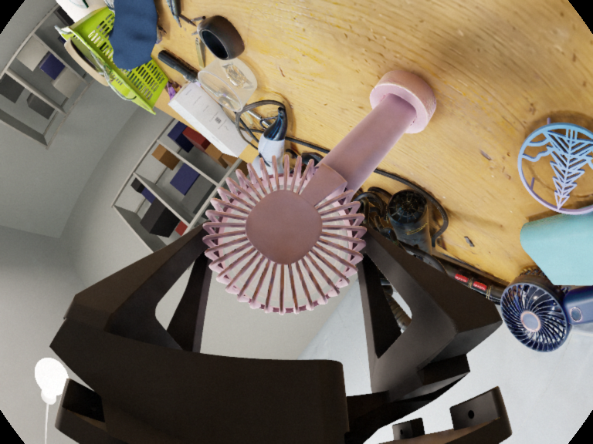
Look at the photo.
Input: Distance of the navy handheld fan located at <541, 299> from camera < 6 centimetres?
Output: Nope
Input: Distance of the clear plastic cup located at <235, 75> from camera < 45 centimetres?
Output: Yep
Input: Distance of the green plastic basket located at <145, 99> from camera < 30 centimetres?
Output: Nope
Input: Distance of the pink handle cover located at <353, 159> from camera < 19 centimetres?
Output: Yep
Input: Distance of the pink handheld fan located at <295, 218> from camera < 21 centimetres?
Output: Yep
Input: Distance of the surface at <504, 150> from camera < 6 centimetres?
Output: Nope
